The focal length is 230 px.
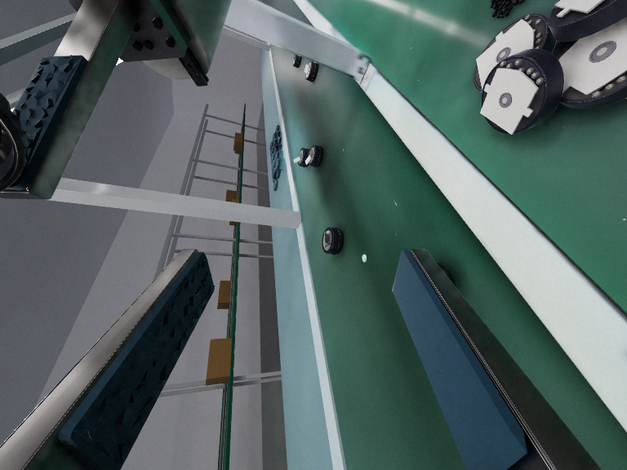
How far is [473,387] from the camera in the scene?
0.148 ft

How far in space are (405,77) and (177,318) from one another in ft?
1.289

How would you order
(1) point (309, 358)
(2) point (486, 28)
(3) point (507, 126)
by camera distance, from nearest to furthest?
(3) point (507, 126)
(2) point (486, 28)
(1) point (309, 358)

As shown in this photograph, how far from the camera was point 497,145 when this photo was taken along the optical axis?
0.661 feet

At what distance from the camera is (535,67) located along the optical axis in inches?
5.87

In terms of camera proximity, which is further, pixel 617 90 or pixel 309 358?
pixel 309 358

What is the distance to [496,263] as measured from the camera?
19.6cm

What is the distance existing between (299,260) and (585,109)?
58.5cm

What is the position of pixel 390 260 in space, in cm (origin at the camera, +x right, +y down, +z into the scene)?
(10.7, 3.6, 31.8)

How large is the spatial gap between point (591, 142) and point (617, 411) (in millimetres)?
161

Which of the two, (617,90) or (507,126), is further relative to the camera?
(507,126)

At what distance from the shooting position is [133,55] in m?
0.120

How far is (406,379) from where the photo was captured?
0.273 meters

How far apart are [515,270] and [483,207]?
0.193ft

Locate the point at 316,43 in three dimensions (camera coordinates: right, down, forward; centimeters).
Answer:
(0.5, -31.1, 37.3)

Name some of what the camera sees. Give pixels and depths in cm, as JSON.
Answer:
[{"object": "dark teal discs", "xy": [277, 162], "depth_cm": 100.8}, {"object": "grey metal post", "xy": [288, 35], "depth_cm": 36.0}]

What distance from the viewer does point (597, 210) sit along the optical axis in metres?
0.144

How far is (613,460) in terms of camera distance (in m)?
0.131
